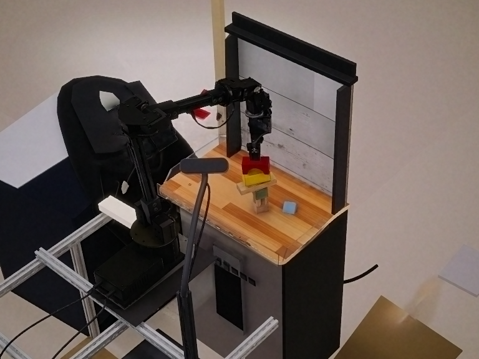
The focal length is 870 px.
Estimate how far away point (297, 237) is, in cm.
199.3
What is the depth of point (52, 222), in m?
2.217
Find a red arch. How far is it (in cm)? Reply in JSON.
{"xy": [263, 161], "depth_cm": 195.4}
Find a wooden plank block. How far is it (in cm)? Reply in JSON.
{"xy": [242, 191], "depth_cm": 197.8}
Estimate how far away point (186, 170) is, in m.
1.611
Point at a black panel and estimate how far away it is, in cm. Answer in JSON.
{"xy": [231, 313], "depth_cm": 222.1}
